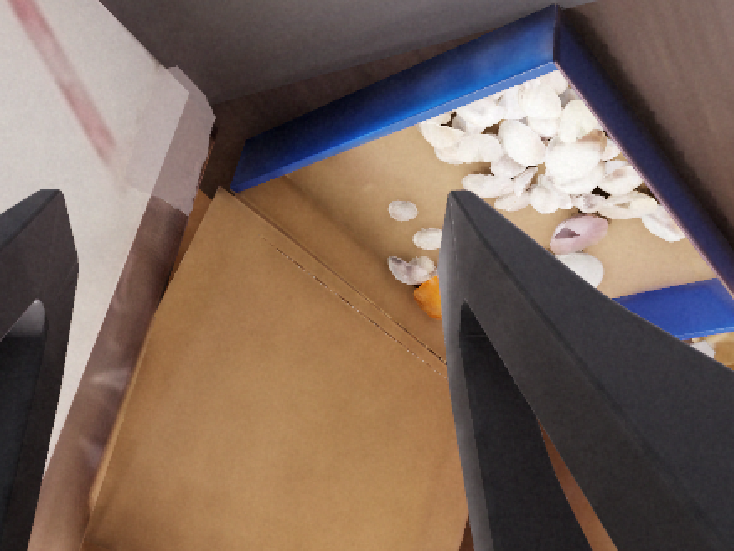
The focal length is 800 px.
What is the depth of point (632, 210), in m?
0.47
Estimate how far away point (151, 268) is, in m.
0.43
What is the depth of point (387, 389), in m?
0.54
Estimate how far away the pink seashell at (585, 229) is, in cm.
47.2
